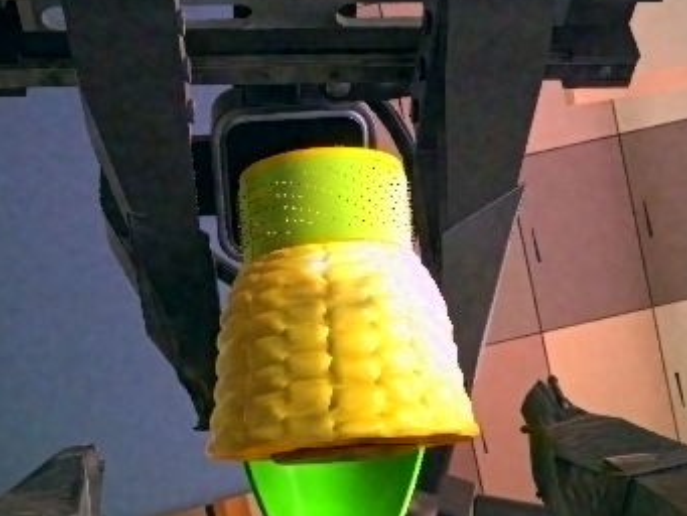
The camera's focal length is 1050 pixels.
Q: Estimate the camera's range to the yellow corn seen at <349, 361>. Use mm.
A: approx. 134 mm
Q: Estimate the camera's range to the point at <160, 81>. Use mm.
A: approx. 179 mm
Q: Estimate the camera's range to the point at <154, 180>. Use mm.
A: approx. 171 mm
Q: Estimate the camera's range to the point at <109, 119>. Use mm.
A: approx. 175 mm
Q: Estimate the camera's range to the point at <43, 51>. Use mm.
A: approx. 222 mm
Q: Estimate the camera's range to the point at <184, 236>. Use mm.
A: approx. 168 mm
